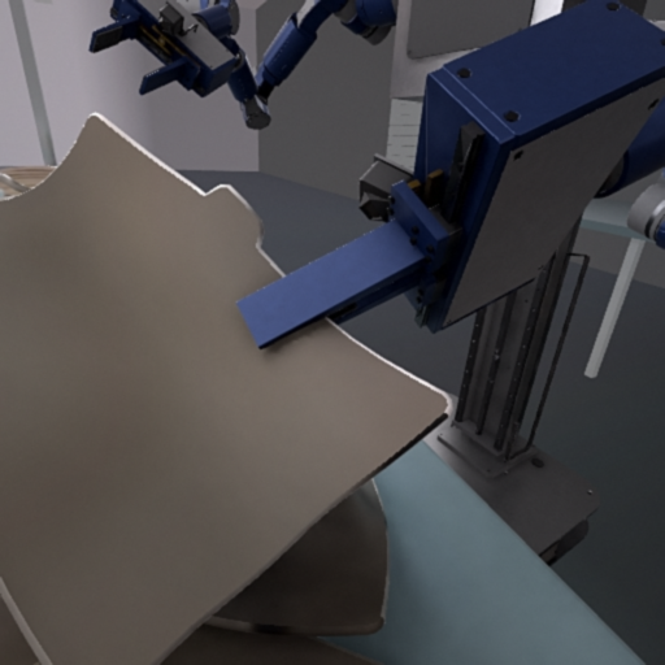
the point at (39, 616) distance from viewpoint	137 mm.
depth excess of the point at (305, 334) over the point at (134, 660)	59 mm.
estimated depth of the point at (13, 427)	186 mm.
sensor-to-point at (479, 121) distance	140 mm.
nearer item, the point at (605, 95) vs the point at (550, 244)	The point at (605, 95).
